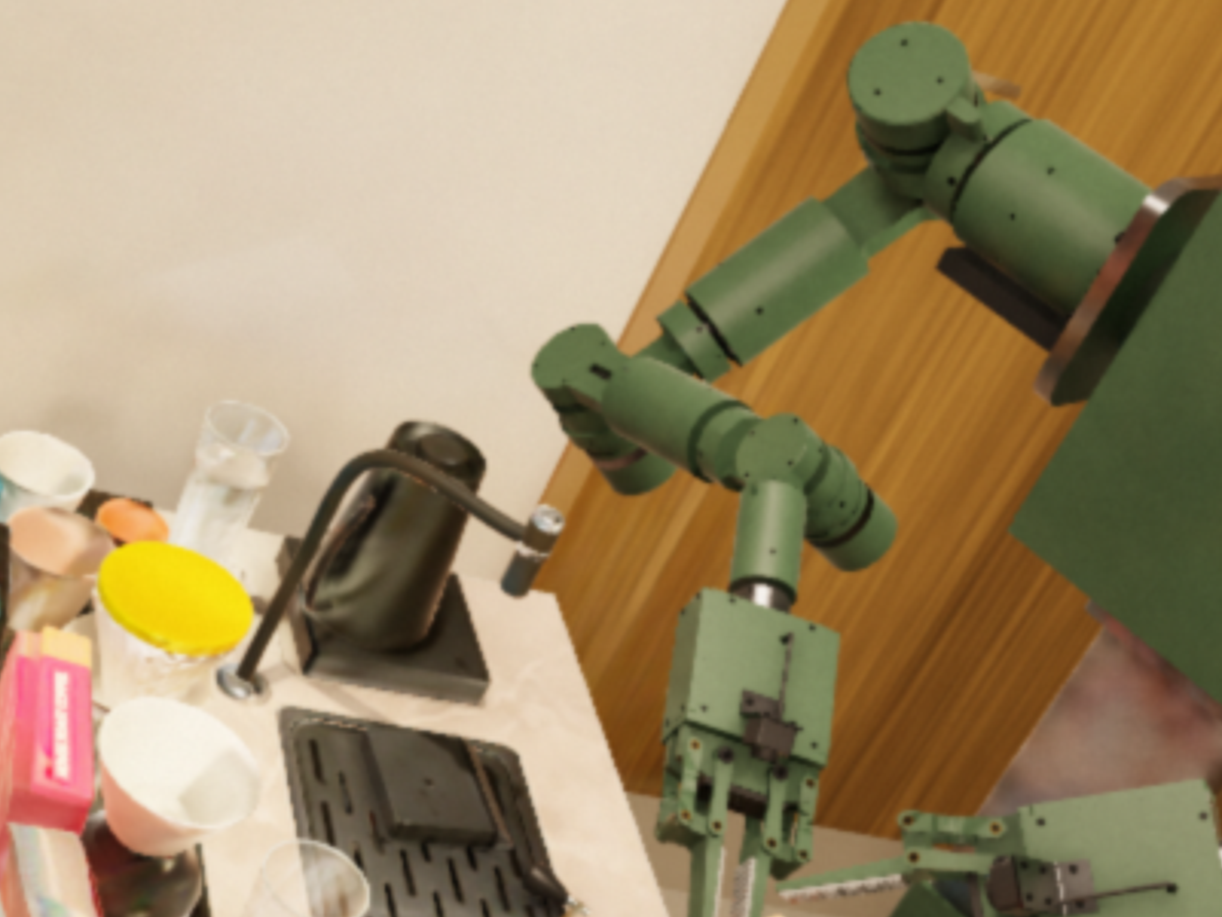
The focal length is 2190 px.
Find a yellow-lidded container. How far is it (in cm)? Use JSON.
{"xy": [157, 615], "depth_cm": 139.5}
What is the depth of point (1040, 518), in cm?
153.5
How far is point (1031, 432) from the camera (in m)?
2.588
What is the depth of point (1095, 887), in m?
1.111
